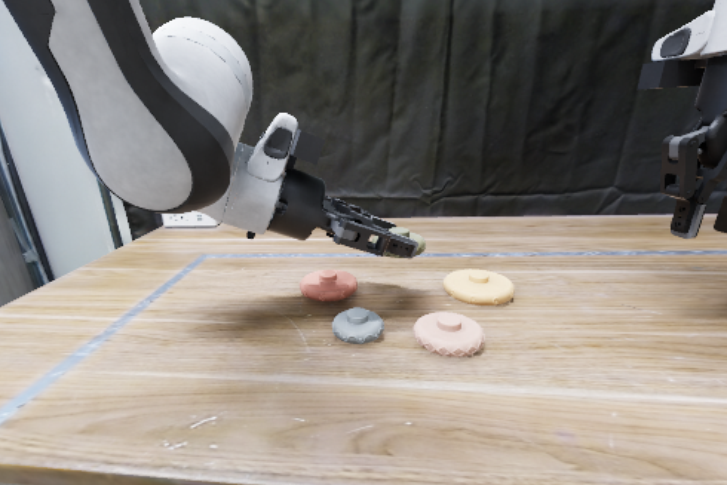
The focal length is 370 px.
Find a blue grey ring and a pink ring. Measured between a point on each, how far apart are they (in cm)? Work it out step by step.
Blue grey ring: at (353, 325), depth ~ 42.1 cm
Pink ring: at (451, 332), depth ~ 39.9 cm
Gap in the image plane ~ 10.5 cm
Depth gap = 42.1 - 39.9 = 2.2 cm
Distance = sqrt(gap in the image plane**2 + depth gap**2) = sqrt(10.5**2 + 2.2**2) = 10.7 cm
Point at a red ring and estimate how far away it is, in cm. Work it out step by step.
Location: (313, 282)
Edge pixels: (300, 285), (357, 285)
Size in pixels = 357 - 300 = 57 px
Actual size ~ 8.2 cm
Distance from the camera = focal length * actual size / size in pixels = 370 * 8.2 / 57 = 53.2 cm
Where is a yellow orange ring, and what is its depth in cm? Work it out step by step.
Location: (481, 292)
Edge pixels: (443, 287), (514, 287)
Size in pixels = 514 - 443 = 71 px
Actual size ~ 9.2 cm
Distance from the camera = focal length * actual size / size in pixels = 370 * 9.2 / 71 = 47.9 cm
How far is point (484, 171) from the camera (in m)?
0.851
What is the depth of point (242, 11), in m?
0.761
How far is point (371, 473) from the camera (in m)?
0.266
